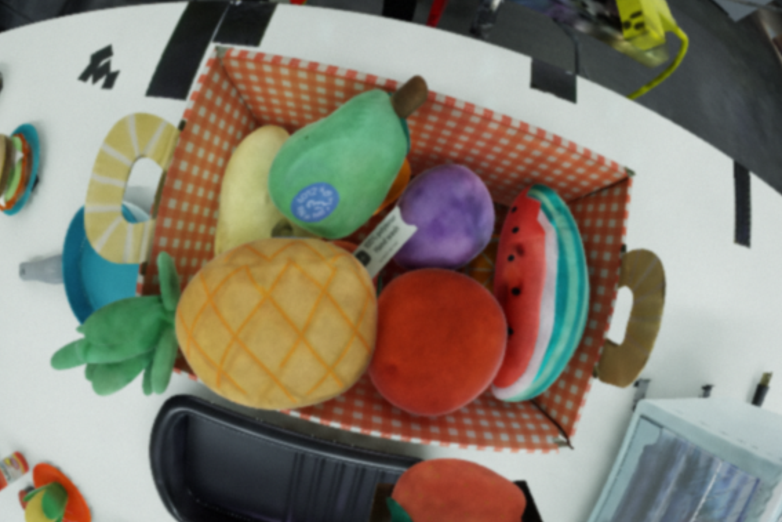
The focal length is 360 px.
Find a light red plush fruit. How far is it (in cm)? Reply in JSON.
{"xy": [483, 508], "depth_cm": 9.0}
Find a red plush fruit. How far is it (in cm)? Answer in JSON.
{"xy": [457, 327], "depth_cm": 15.8}
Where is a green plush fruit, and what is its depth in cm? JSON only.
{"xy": [311, 167], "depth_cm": 15.1}
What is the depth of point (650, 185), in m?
0.313
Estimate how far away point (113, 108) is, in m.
0.225
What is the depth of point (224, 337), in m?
0.122
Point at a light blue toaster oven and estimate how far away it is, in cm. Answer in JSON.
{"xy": [668, 459], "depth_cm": 21.5}
